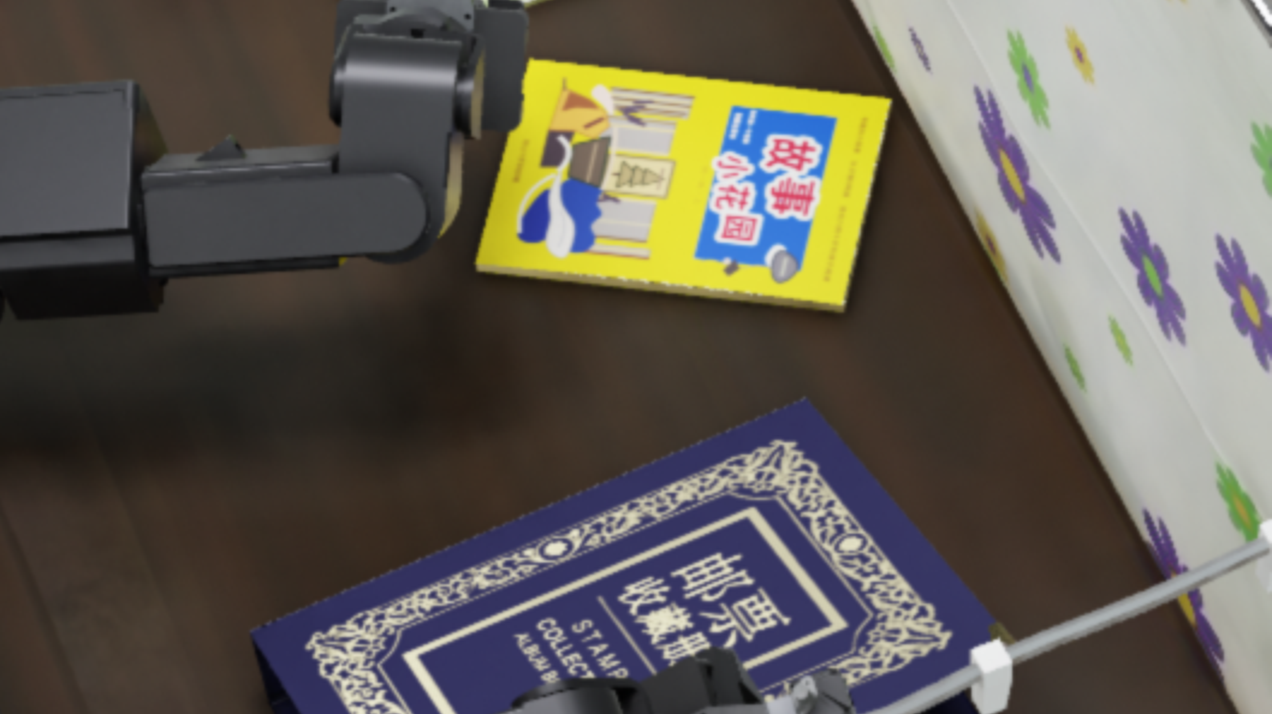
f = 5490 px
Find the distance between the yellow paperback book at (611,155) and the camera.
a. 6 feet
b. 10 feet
b
